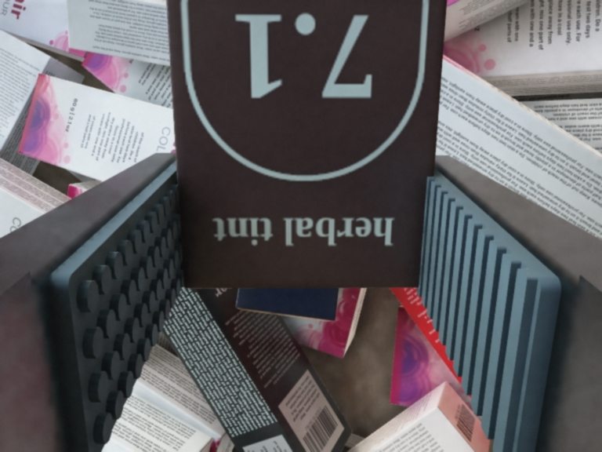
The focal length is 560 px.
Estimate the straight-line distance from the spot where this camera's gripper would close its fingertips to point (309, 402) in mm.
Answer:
163

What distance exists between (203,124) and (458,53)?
0.553ft

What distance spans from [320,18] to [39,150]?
10.25 inches

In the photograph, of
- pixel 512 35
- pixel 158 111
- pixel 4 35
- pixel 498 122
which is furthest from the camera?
pixel 4 35

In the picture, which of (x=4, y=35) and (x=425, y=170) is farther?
(x=4, y=35)

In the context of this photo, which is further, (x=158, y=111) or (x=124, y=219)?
(x=158, y=111)

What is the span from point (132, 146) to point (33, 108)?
0.229 feet

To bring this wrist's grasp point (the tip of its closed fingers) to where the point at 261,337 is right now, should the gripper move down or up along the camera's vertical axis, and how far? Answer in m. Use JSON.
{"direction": "down", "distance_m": 0.051}

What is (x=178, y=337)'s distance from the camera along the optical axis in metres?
0.24

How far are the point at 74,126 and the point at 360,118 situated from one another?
0.24 metres

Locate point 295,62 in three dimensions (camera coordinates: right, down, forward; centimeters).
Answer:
(-0.1, -2.6, 8.9)

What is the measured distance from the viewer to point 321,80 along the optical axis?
0.296 ft

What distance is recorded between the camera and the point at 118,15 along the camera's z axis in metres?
0.27

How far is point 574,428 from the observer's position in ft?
0.17

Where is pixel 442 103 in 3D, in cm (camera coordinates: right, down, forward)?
(4.8, -4.2, 19.1)

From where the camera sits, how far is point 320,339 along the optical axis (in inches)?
10.71

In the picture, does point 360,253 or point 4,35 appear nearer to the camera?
point 360,253

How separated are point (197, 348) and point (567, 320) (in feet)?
0.67

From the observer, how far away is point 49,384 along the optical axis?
5.3cm

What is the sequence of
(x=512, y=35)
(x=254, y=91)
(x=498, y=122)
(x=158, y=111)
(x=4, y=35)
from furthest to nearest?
(x=4, y=35)
(x=158, y=111)
(x=512, y=35)
(x=498, y=122)
(x=254, y=91)

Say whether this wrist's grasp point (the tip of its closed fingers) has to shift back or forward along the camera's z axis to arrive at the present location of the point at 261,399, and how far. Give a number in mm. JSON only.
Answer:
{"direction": "forward", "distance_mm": 121}

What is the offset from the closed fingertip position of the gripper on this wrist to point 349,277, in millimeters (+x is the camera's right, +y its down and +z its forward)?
(9, 12, -11)

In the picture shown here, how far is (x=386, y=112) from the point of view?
0.302ft

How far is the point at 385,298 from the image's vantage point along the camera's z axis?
29.4 centimetres

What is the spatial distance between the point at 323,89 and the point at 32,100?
268 mm

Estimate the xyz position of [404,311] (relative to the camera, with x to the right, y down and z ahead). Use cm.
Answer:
(4.8, 4.0, 26.1)

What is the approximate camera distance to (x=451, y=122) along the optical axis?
0.19 meters
